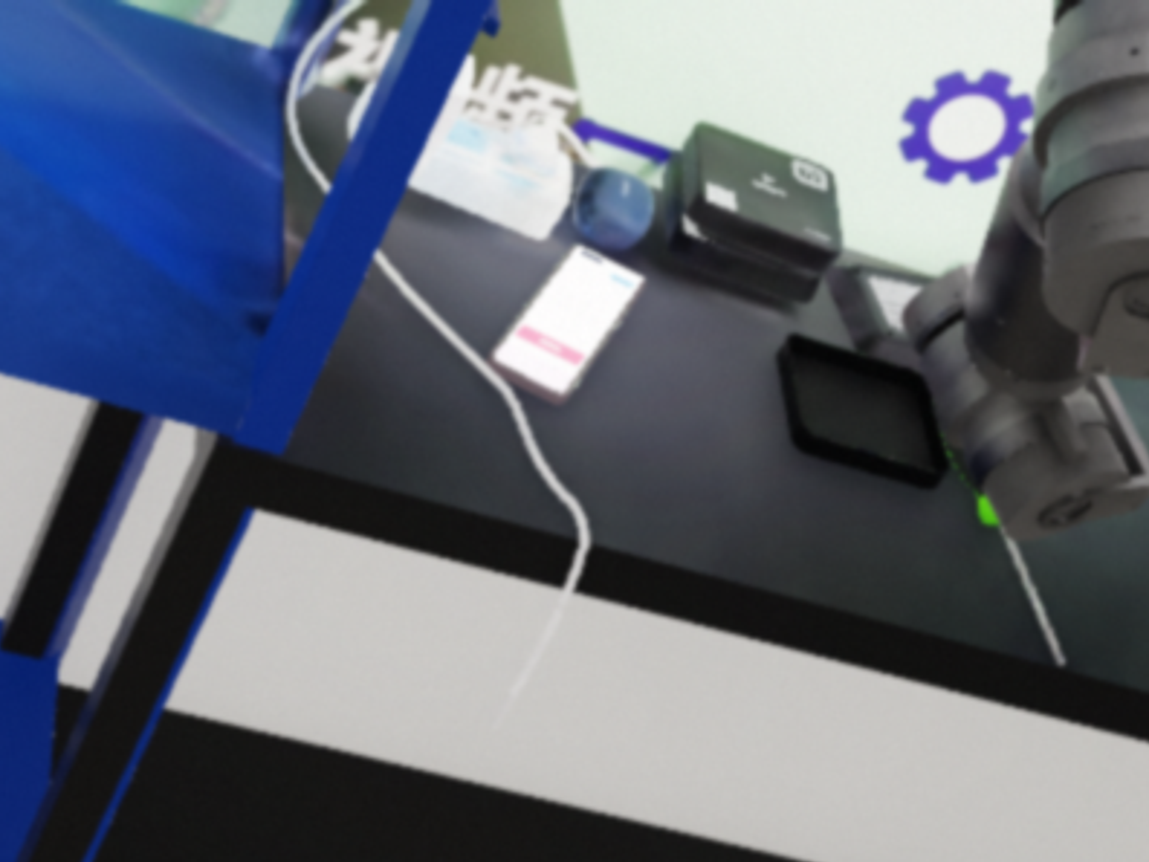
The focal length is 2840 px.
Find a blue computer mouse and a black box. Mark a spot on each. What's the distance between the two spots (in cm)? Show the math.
Blue computer mouse: at (615, 221), depth ≈ 193.7 cm
Black box: at (794, 218), depth ≈ 193.5 cm
Gap in the image plane ≈ 12.2 cm
Depth gap = 193.7 - 193.5 = 0.2 cm
Straight-line distance = √(gap in the image plane² + depth gap²) = √(12.2² + 0.2²) = 12.2 cm
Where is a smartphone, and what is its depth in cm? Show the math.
Pixel: (574, 342)
Edges: (529, 298), (601, 348)
Apparent size = √((601 - 529)² + (348 - 298)²) = 88 px
Physical size ≈ 5.8 cm
Distance = focal length × physical size / apparent size = 2840 × 5.8 / 88 = 187.2 cm
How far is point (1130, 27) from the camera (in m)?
1.176
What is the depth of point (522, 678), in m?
1.752
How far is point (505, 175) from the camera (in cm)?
190.6
